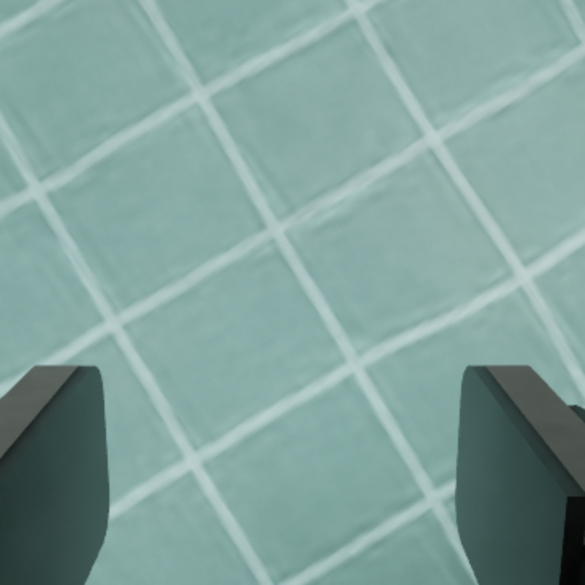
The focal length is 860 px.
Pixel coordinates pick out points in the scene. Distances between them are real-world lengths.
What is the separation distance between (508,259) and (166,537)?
11.2 centimetres

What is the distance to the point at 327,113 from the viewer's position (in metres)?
0.223

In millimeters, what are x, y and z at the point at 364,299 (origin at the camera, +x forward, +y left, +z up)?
(221, -18, -2)

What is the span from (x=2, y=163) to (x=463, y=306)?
0.402 feet

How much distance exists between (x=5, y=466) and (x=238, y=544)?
15.5cm

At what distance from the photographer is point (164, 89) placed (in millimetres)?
222

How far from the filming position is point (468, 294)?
0.727 feet

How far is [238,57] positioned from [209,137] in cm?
2.2

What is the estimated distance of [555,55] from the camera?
22.6 cm

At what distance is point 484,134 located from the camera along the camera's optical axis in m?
0.224

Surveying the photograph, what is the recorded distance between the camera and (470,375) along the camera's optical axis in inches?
3.83

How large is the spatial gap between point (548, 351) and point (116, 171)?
0.392 feet

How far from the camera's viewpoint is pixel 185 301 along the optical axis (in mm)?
219

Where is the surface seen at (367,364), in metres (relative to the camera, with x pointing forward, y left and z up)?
(0.220, -0.019, -0.018)

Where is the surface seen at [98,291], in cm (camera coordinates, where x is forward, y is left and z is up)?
(21.9, 4.9, 0.0)

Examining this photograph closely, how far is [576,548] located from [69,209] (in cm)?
17.8

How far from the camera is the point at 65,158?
0.220 metres

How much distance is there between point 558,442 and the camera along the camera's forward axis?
75 millimetres
